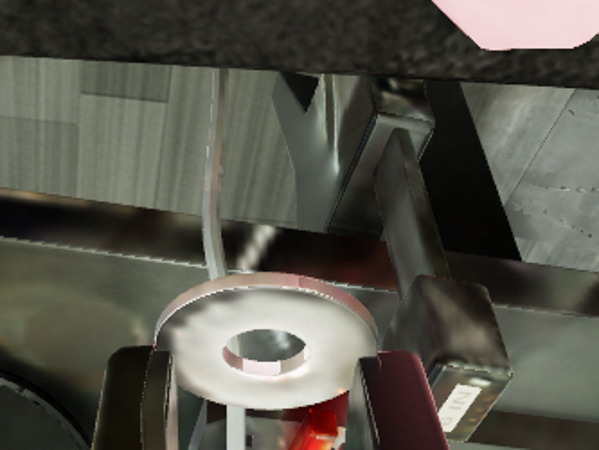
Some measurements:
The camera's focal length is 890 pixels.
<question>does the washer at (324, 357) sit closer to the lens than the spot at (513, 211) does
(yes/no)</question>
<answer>yes</answer>
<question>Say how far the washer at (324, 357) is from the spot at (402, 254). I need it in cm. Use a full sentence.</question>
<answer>The washer at (324, 357) and the spot at (402, 254) are 14.7 cm apart.</answer>
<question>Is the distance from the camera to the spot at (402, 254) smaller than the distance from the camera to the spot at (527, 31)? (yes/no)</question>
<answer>no</answer>
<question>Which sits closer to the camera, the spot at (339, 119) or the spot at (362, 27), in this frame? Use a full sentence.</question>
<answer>Looking at the spot at (339, 119) and the spot at (362, 27), what sits nearer the lens is the spot at (362, 27).</answer>
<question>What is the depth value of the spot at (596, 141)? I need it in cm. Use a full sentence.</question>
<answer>The z-distance from the camera to the spot at (596, 141) is 136.6 cm.</answer>
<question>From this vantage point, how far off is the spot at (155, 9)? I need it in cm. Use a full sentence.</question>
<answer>From the viewpoint of this photo, the spot at (155, 9) is 20.1 cm away.</answer>
